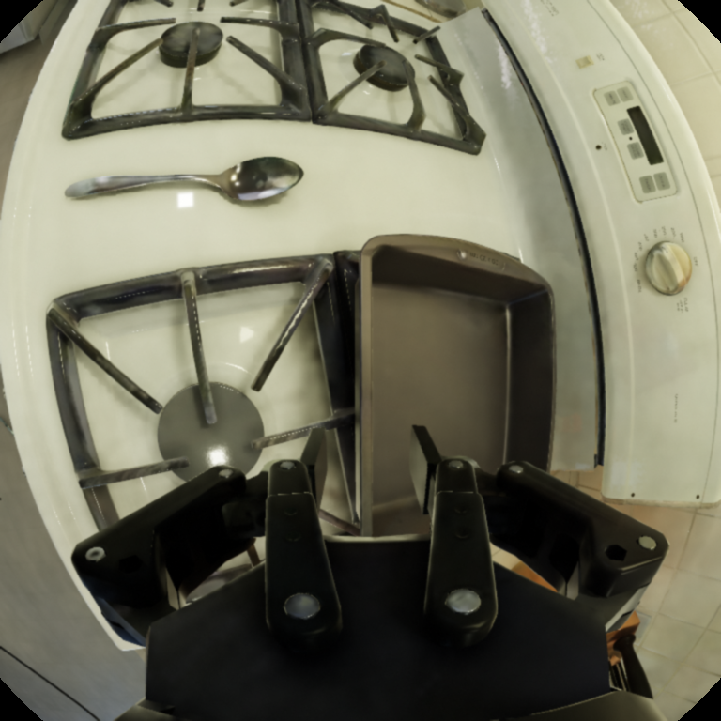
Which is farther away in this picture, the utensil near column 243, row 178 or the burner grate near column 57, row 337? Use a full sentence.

Comparing how far the utensil near column 243, row 178 and the burner grate near column 57, row 337 are from the camera, the farther is the utensil.

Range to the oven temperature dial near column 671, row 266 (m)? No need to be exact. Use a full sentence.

The oven temperature dial near column 671, row 266 lies at roughly 0.20 meters from the camera.

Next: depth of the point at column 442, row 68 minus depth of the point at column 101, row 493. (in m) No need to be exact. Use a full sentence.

The depth offset of the point at column 442, row 68 relative to the point at column 101, row 493 is 0.13 meters.

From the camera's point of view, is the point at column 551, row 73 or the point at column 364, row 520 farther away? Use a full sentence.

Comparing how far the point at column 364, row 520 and the point at column 551, row 73 are from the camera, the farther is the point at column 551, row 73.

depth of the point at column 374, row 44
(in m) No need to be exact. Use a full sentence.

The estimated depth of the point at column 374, row 44 from the camera is 0.26 meters.

